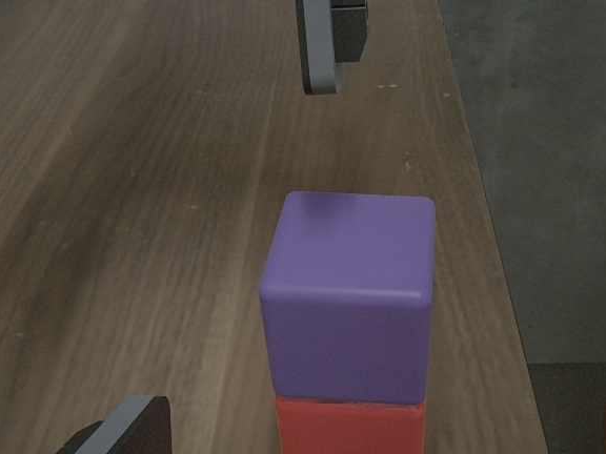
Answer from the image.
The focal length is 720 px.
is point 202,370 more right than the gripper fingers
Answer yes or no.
No
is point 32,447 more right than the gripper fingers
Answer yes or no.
No
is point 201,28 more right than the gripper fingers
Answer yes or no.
No
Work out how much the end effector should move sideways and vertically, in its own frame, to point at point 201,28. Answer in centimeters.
left: 12.6 and up: 12.5
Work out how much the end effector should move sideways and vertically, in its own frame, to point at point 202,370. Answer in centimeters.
left: 6.6 and down: 2.5
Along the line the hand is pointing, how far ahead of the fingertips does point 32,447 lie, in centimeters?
7.9
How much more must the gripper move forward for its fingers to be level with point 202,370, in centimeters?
10.6
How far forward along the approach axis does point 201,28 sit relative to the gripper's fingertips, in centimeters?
36.4
